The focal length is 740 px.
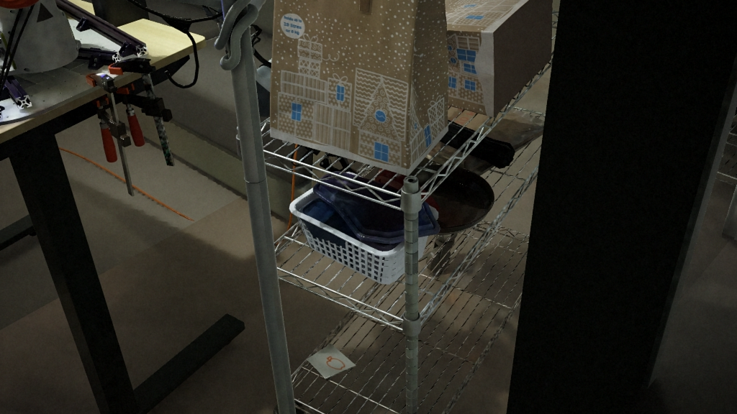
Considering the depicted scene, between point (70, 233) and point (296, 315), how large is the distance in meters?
0.952

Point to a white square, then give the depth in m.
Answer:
[333, 358], 1.953 m

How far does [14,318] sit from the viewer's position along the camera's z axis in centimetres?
247.4

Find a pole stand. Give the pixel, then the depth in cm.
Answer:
(242, 61), 86.8 cm

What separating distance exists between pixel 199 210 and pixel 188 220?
69 millimetres

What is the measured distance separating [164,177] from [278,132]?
1868 mm

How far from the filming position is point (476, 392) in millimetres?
2168

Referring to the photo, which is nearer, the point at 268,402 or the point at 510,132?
the point at 510,132

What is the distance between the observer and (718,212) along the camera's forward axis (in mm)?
2860

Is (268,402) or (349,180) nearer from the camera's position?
(349,180)

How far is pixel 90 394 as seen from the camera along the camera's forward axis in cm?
219.9

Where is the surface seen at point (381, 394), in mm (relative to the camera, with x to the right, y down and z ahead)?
(39, 553, 2172)

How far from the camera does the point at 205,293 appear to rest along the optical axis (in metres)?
2.550

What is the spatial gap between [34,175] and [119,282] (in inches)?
44.80

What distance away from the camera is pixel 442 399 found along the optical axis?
2.151m

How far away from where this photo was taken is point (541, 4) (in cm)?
154.4

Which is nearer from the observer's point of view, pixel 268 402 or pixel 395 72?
pixel 395 72

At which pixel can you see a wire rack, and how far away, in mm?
(414,203), 1267 mm

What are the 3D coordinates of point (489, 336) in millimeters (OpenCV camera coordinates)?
(387, 415, 2351)

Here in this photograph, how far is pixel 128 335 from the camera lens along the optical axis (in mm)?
2395
